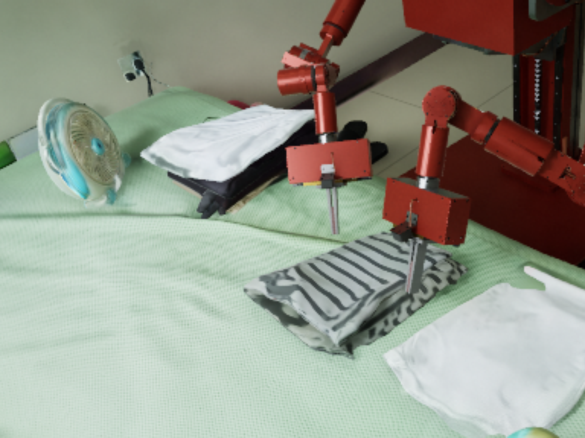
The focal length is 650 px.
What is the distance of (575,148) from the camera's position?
1.670 meters

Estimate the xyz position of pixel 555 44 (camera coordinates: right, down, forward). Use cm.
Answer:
(57.3, -38.1, 140.1)

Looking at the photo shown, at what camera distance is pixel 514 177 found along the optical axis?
5.572 feet

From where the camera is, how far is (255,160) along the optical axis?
1.461 m

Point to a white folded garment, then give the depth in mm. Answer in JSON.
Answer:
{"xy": [197, 152], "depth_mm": 1481}

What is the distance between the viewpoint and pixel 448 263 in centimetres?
116.4

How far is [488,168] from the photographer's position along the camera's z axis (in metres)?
1.758

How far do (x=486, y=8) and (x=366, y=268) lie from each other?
1.772 ft

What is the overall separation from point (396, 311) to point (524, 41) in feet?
1.863

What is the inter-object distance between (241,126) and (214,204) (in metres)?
0.231

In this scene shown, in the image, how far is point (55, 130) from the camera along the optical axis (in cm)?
149.5

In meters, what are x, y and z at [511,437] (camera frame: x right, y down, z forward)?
(0.262, 0.262, 0.772)

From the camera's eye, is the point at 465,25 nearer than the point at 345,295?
No

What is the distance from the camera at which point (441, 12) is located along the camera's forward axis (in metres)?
1.319

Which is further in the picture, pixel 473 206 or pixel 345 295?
pixel 473 206

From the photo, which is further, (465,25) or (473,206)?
(473,206)

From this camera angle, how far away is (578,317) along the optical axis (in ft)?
3.348

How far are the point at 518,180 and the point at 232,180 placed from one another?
0.766m
